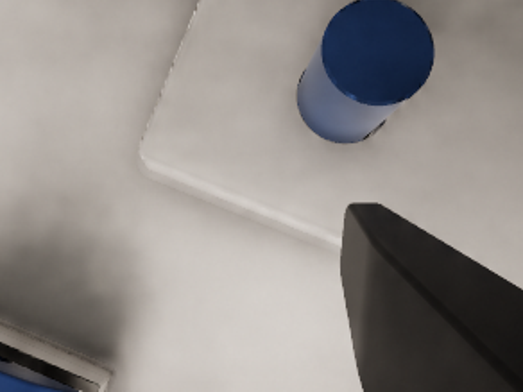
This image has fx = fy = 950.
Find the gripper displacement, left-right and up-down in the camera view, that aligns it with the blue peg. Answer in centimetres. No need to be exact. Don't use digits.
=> Right three centimetres and up two centimetres.
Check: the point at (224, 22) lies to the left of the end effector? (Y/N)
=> N.
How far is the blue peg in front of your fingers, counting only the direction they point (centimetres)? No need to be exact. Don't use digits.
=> Two centimetres.
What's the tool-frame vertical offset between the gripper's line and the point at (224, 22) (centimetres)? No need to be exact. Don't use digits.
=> Up one centimetre.
